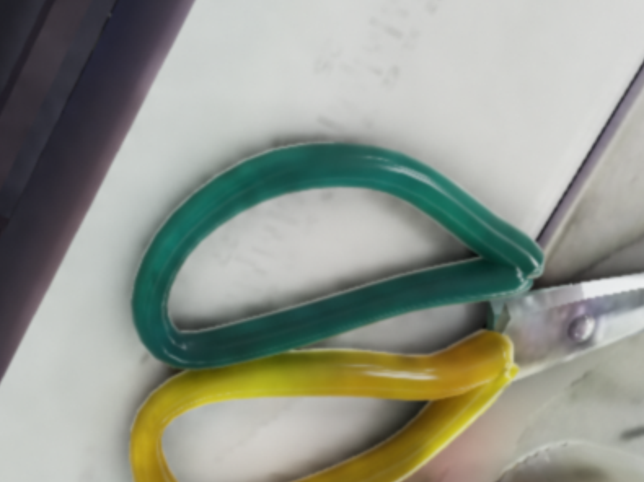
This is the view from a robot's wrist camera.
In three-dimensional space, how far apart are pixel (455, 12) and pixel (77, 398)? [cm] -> Looks like 12.8 cm.
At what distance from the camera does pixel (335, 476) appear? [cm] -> The depth is 30.1 cm.
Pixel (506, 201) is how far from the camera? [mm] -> 295 mm or so.
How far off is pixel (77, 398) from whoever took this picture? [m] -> 0.263 m, roughly.
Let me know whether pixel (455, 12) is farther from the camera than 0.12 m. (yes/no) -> yes
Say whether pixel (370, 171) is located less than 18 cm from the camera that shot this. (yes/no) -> no
